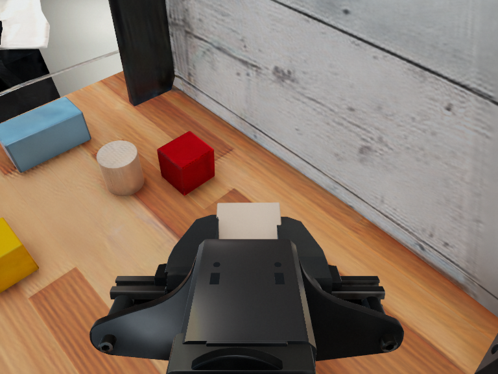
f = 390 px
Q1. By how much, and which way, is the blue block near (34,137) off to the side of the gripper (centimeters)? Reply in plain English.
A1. To line the gripper up with the blue block near (34,137), it needs to move 16.0 cm to the left.

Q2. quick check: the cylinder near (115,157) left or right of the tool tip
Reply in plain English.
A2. The lateral correction needed for the cylinder near (115,157) is to the left.

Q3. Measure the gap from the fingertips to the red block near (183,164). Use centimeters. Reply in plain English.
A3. The Euclidean distance from the gripper fingertips to the red block near (183,164) is 10.6 cm.

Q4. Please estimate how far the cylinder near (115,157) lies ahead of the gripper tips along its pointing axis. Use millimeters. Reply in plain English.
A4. The along-axis distance from the fingertips to the cylinder near (115,157) works out to 98 mm.

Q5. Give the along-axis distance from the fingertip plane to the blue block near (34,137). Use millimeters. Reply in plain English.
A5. Along the gripper's pointing direction, the blue block near (34,137) lies ahead of the fingertips by 121 mm.

